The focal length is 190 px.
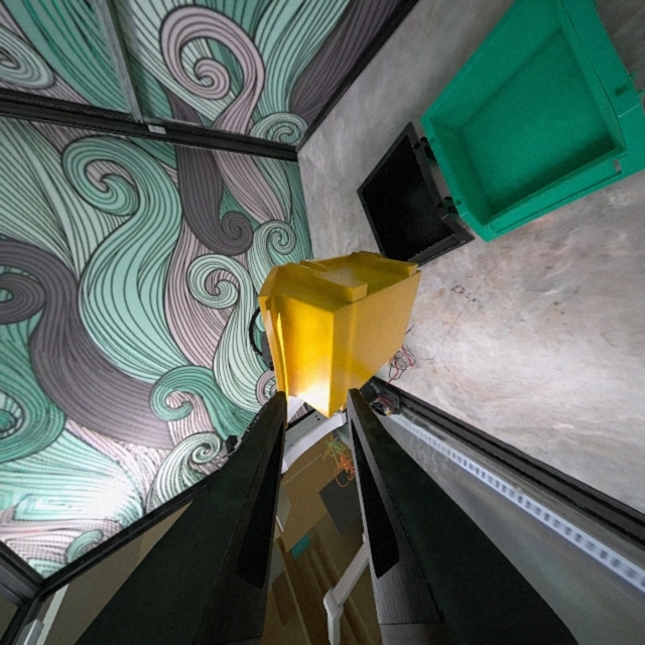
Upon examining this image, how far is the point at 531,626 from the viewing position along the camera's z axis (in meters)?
0.03

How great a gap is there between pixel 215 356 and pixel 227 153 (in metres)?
0.61

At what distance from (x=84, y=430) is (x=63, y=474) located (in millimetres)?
115

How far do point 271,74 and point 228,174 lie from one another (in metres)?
0.25

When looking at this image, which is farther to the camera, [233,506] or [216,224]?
[216,224]

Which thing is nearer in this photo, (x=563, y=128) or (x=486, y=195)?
(x=563, y=128)

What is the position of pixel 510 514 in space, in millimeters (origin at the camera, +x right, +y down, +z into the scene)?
(378, 386, 375)

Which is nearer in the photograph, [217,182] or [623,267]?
[623,267]

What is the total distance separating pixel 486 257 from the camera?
0.29 metres

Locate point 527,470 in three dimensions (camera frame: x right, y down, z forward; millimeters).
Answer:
(361, 260, 328)

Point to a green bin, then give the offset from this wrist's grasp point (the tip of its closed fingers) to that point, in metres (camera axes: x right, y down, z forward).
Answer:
[550, 135], offset (0.263, -0.252, 0.112)

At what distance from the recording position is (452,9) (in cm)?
24.6

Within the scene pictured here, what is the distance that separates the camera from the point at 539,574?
36.4 centimetres

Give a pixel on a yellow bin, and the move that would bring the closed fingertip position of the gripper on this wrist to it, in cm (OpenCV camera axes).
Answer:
[333,337], offset (1.0, -3.1, 1.6)

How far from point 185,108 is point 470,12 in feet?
1.77

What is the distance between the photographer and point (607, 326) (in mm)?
221

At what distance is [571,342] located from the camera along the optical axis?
0.808ft

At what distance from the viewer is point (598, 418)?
0.812 ft

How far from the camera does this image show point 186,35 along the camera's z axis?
30.5cm
